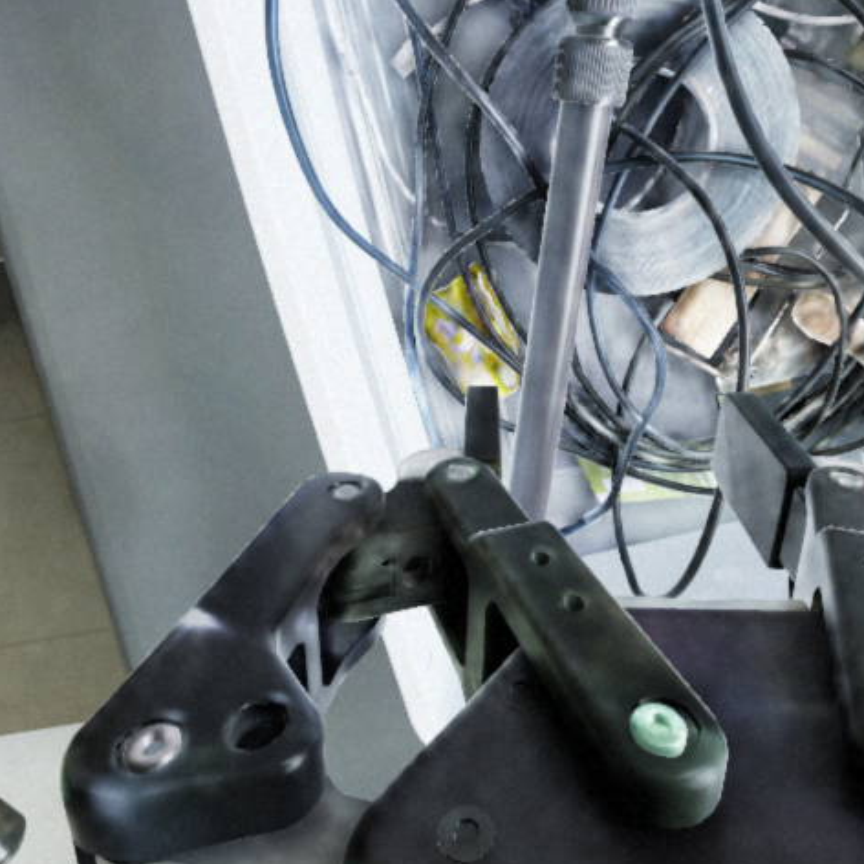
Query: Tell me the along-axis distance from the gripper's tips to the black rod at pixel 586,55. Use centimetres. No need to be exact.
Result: 17 cm
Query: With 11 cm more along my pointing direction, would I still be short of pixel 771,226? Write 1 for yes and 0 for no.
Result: 1
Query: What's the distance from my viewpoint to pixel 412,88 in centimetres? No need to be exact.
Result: 41 cm
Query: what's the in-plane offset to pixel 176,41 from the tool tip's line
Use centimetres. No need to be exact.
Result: Left 20 cm, then up 10 cm
